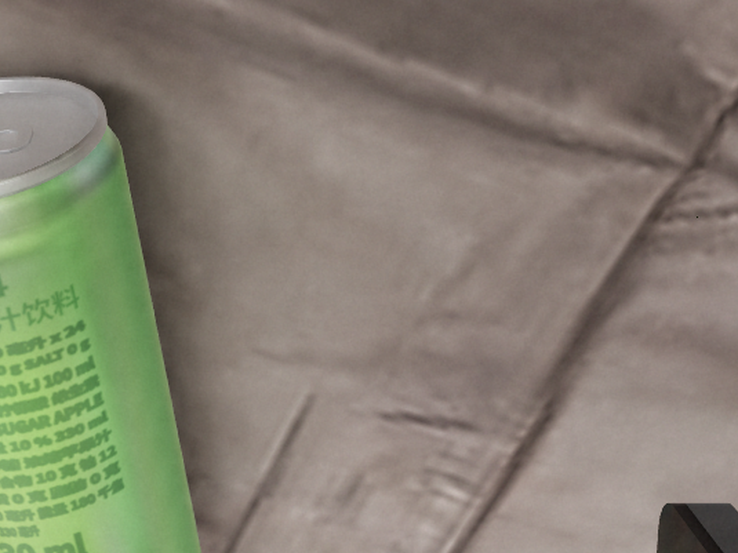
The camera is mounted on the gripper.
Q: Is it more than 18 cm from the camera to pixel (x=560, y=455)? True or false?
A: true
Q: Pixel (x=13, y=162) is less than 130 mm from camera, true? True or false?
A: false
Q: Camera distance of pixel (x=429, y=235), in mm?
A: 295 mm
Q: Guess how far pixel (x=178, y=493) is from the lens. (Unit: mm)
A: 285 mm
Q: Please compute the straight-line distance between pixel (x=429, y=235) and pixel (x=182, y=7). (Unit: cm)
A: 7.9 cm
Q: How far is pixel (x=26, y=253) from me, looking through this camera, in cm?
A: 22.9 cm
